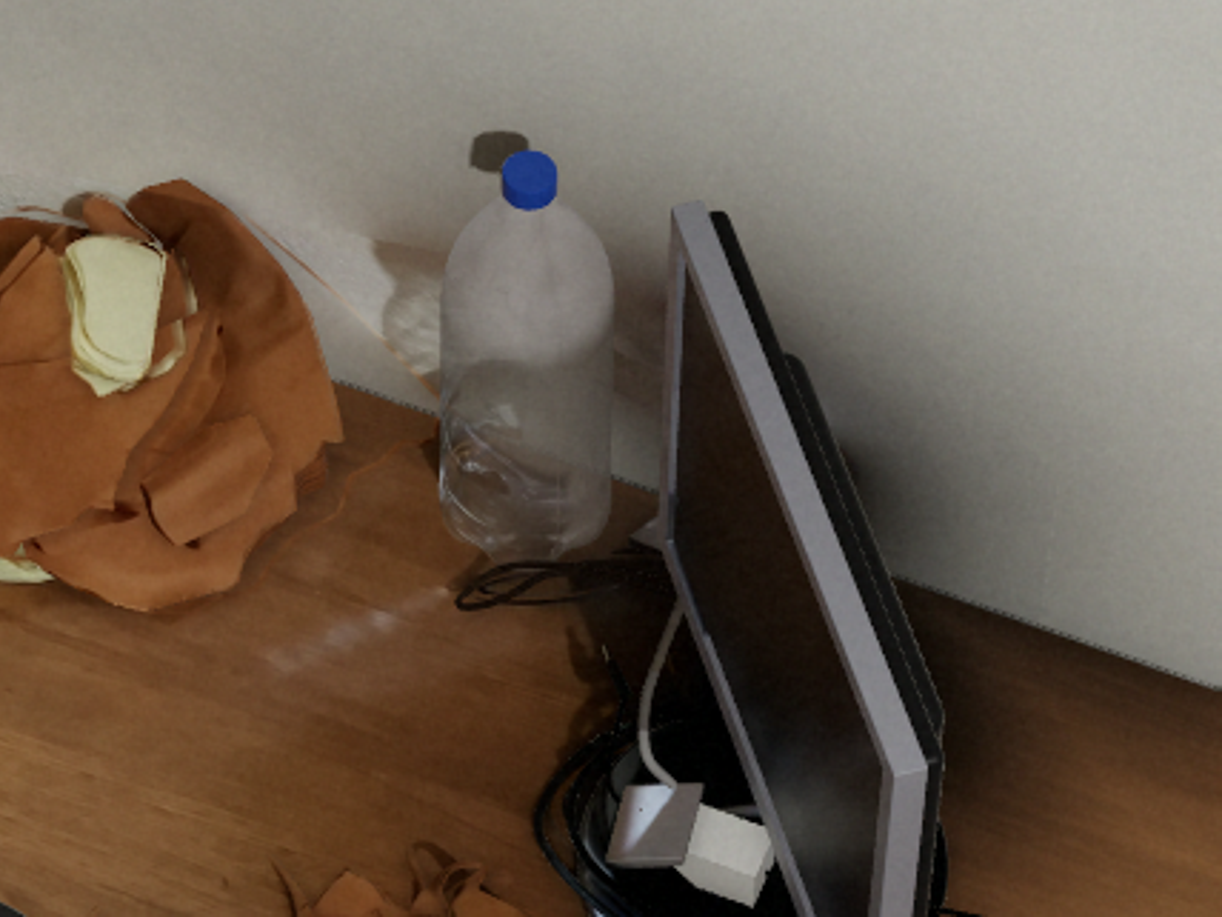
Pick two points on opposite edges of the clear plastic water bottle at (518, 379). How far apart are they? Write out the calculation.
Real span ≈ 9.8 cm
Endpoints: (439, 379), (613, 379)
Apparent span = 613 - 439 = 174 px
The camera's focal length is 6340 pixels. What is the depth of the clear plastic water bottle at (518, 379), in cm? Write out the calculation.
Depth = focal length * real span / apparent span = 6340 * 9.8 / 174 = 357.1 cm
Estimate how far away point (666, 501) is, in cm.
356.2
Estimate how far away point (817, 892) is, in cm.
341.6
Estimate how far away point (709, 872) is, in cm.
350.8
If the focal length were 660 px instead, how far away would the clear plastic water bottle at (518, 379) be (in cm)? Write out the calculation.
Depth = focal length * real span / apparent span = 660 * 9.8 / 174 = 37.2 cm
